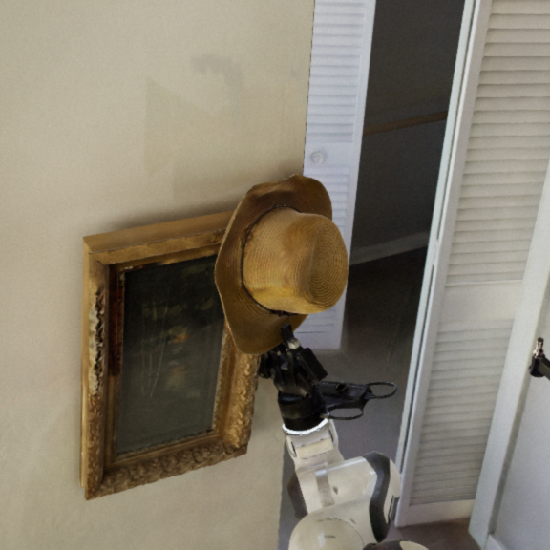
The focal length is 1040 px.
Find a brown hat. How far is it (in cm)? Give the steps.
Pixel: (285, 249)
Edges: (216, 283), (343, 242)
Size in the image = √((343 − 216)² + (283 − 242)²) = 133 px
True size ≈ 21.3 cm
Distance = focal length × true size / size in the image = 1040 × 21.3 / 133 = 166.6 cm
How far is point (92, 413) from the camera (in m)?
1.66
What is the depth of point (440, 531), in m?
3.21
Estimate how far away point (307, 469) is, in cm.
176.0
